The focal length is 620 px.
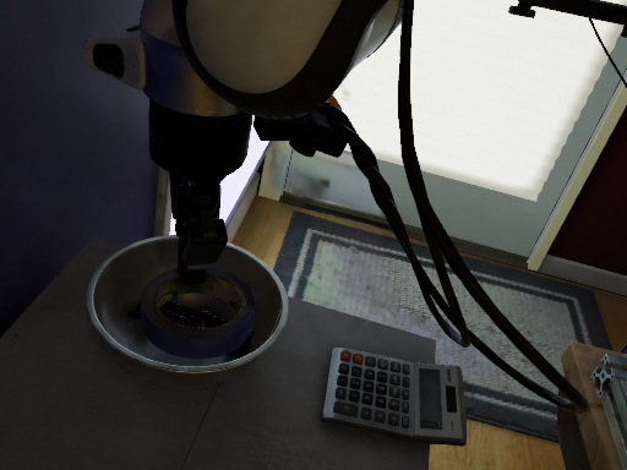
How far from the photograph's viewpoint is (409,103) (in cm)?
27.7

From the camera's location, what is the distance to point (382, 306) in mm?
1946

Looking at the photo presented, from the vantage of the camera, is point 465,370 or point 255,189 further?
point 255,189

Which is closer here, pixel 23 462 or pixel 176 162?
pixel 176 162

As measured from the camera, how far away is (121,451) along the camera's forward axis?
54.8cm

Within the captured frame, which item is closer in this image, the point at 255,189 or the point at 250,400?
the point at 250,400

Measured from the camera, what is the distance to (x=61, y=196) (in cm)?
72.7

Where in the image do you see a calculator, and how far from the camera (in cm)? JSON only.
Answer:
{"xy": [382, 387], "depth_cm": 64.9}

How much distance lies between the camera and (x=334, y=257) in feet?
6.89

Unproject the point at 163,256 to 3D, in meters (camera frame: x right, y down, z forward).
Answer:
(-0.167, 0.024, 0.686)

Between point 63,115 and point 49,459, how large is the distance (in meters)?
0.36

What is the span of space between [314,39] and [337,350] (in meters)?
0.46

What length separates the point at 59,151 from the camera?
68.8 centimetres

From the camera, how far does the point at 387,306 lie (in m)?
1.95

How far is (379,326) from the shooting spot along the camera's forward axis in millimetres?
749

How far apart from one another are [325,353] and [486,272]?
163.9 centimetres

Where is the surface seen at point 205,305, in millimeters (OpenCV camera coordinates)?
(-123, 80, 702)

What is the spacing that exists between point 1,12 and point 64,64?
0.13 metres
